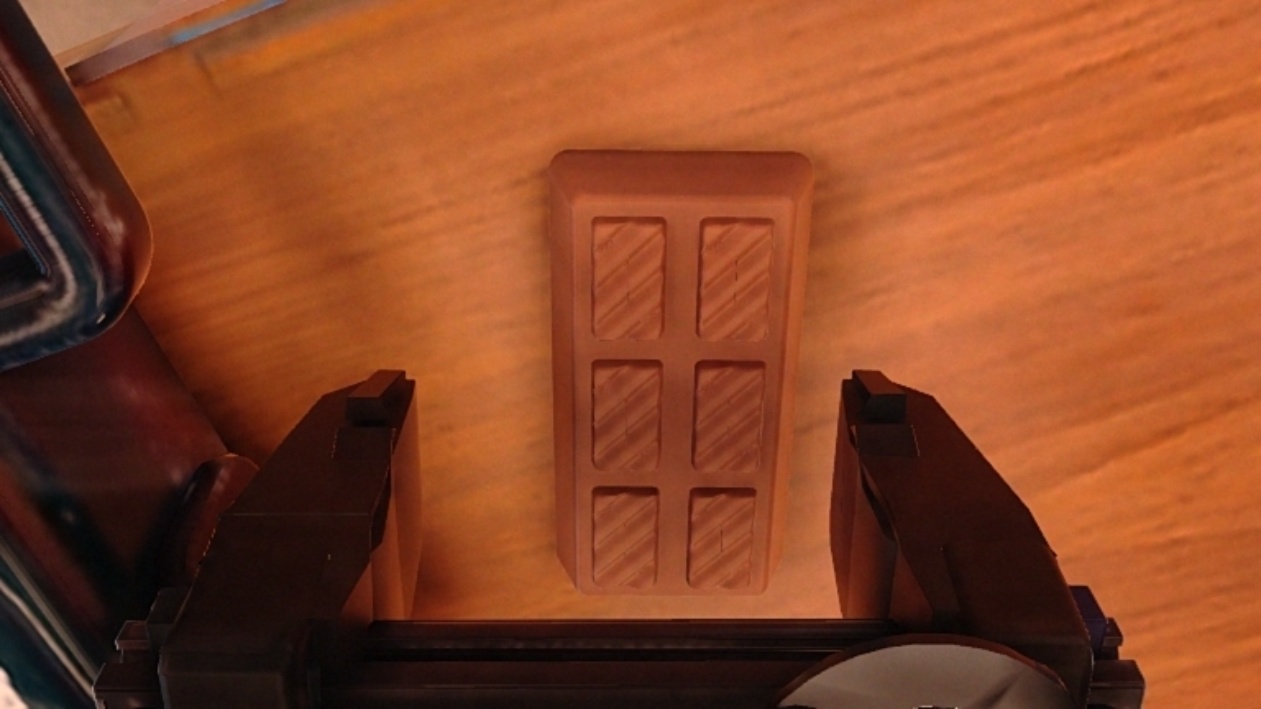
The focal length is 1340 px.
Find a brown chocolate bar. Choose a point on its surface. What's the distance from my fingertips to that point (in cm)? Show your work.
Where the fingertips would meet: pixel (625, 463), depth: about 17.1 cm
Brown chocolate bar: pixel (644, 481), depth: about 18.8 cm
Forward = object depth - fingertip depth = 18.8 - 17.1 = 1.7 cm
Right of the fingertips: about 0.3 cm
Down from the fingertips: about 0.4 cm
Distance = sqrt(forward^2 + right^2 + down^2) = sqrt(1.7^2 + 0.3^2 + 0.4^2) = 1.8 cm
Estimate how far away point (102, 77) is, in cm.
17.1
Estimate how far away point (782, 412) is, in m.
0.184
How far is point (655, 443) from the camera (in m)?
0.183
